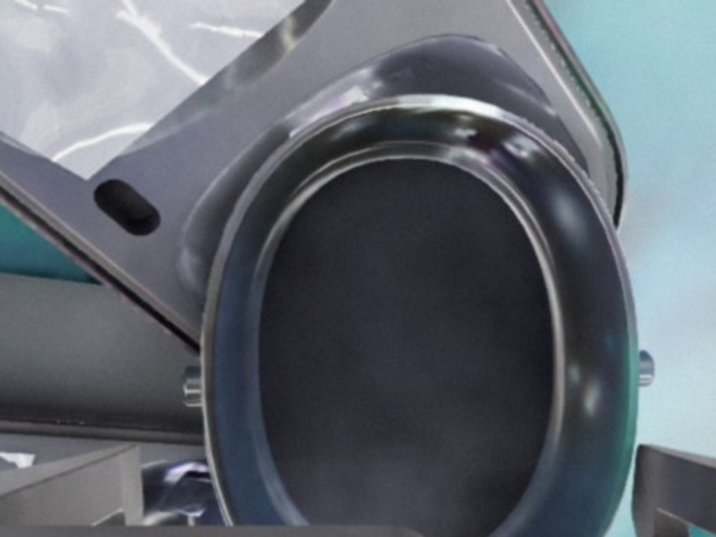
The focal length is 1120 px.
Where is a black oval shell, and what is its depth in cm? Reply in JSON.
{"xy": [462, 321], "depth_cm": 21.2}
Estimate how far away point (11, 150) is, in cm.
17.1
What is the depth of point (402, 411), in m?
0.212
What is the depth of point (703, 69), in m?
0.251
